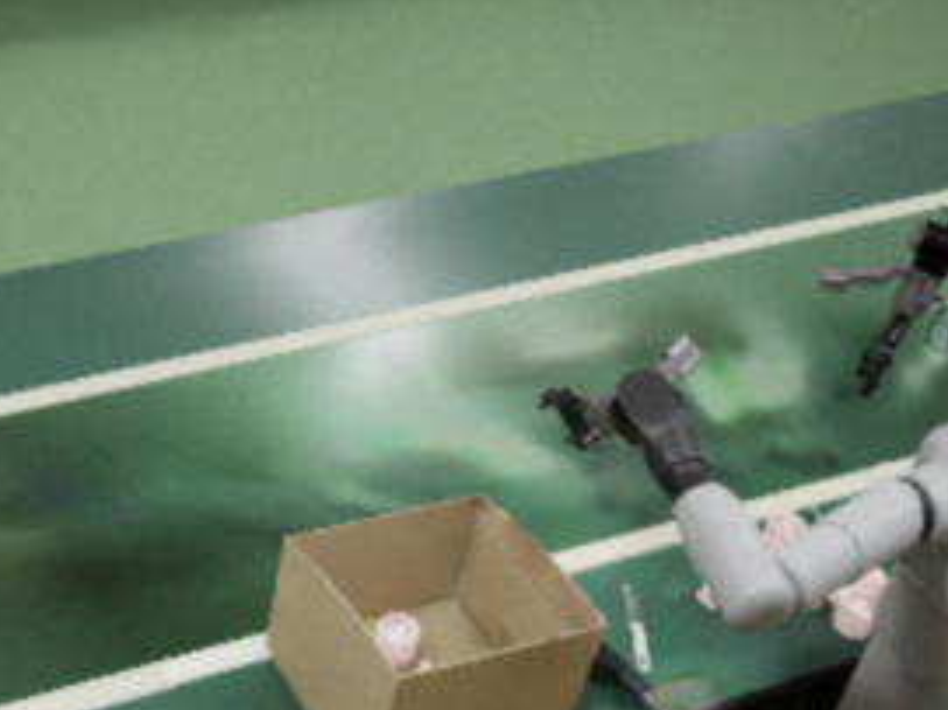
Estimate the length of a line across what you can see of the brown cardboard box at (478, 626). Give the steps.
Real size ≈ 43.6 cm
Edge pixels: (287, 680), (587, 597)
Size in pixels = √((587 - 287)² + (680 - 597)²) = 311 px
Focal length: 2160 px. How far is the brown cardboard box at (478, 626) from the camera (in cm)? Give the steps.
Depth = focal length × real size / size in pixels = 2160 × 43.6 / 311 = 302.8 cm
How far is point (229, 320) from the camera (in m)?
3.68
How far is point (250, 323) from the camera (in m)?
3.68
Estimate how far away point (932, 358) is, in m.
3.85
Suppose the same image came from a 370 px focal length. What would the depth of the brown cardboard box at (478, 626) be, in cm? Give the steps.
Depth = focal length × real size / size in pixels = 370 × 43.6 / 311 = 51.9 cm
